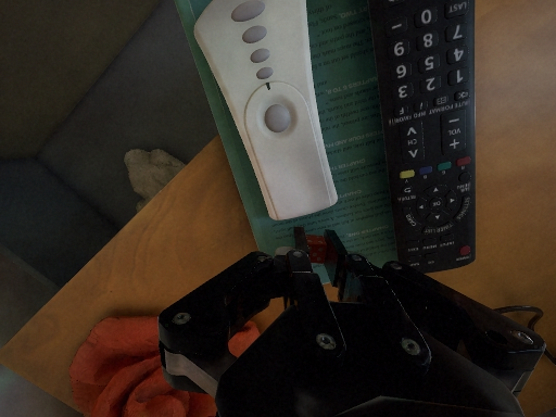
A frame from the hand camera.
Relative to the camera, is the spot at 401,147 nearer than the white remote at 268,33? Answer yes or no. no
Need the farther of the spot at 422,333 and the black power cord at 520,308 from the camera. the black power cord at 520,308
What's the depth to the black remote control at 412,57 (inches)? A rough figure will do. approx. 5 in
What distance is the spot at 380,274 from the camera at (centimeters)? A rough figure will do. approx. 12 cm
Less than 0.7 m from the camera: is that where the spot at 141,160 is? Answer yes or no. yes
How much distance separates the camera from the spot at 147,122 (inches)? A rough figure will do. approx. 16 in
